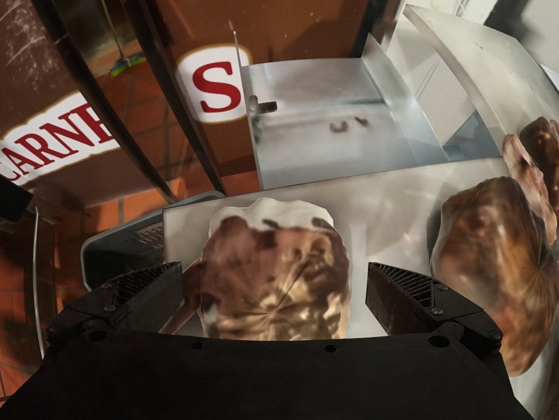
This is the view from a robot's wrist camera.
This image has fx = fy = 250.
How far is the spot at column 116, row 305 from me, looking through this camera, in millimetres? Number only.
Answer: 75
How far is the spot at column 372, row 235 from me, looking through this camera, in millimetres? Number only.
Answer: 187
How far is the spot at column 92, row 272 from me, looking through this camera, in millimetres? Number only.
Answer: 487
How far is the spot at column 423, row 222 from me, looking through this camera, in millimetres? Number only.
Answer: 190
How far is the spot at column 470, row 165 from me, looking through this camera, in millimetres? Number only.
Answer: 210
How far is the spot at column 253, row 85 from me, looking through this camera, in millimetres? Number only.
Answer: 379
